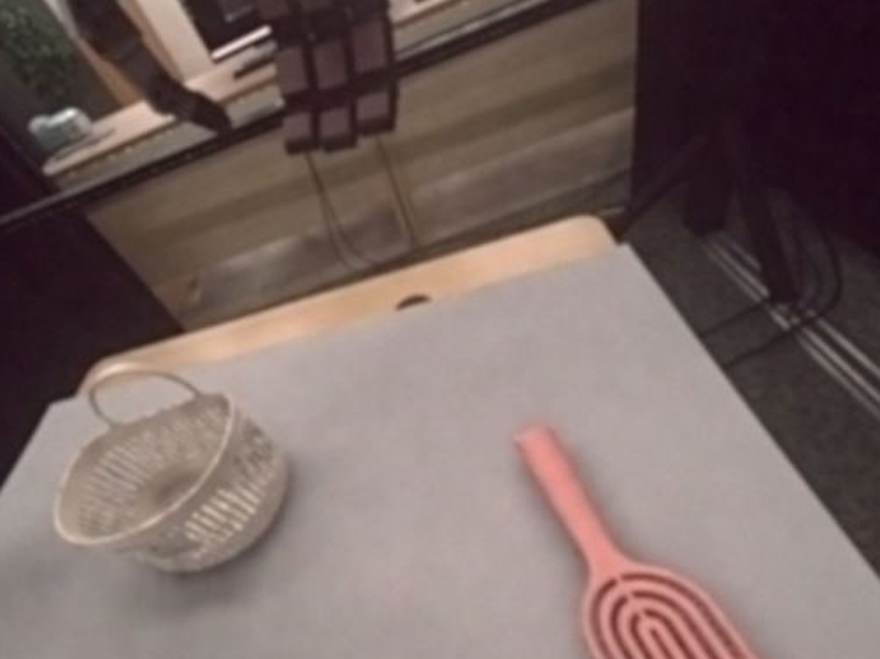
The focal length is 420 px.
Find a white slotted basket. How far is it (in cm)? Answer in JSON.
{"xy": [177, 477], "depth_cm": 44.1}
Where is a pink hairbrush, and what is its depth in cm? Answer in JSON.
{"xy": [577, 510], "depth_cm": 28.1}
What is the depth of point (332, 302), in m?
0.606
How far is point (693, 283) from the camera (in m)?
1.229
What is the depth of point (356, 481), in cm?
38.3
